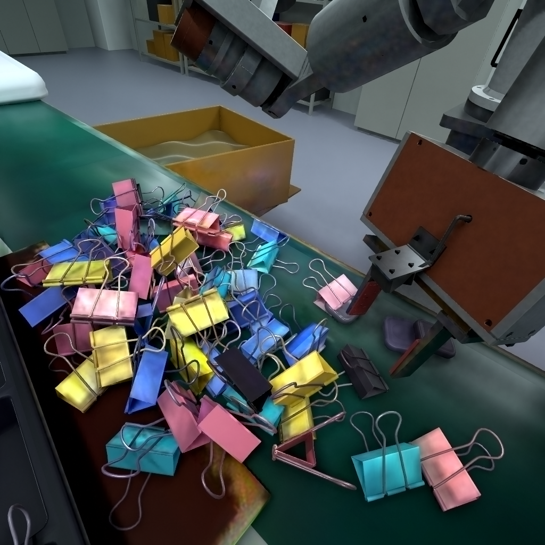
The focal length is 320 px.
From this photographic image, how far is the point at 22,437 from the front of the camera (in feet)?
0.824

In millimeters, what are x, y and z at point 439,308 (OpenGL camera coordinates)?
(289, -63, -559)

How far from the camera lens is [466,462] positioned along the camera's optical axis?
287 mm

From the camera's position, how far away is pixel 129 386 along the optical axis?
0.999ft

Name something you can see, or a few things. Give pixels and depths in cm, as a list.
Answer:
- pink clip (227, 436): 25.6 cm
- blue clip (147, 381): 28.2 cm
- yellow clip (72, 276): 30.9 cm
- black binder clip (349, 357): 34.0 cm

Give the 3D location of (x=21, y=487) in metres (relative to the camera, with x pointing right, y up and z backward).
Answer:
(-0.177, -0.151, -0.228)

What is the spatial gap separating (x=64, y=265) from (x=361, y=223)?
182.4 cm

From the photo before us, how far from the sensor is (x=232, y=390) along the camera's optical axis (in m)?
0.289

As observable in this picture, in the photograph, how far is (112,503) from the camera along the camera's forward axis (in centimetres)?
23.7

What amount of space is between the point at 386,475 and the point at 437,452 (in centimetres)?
5.1

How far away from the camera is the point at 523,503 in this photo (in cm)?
26.7

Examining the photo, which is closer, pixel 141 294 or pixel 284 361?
pixel 284 361

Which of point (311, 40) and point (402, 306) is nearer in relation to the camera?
point (311, 40)

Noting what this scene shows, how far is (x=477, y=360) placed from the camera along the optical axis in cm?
36.9

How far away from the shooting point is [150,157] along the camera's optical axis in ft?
3.825

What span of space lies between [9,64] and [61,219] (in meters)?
0.816

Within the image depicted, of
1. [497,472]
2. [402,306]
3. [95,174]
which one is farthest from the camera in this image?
[95,174]

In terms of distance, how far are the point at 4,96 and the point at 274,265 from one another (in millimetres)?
960
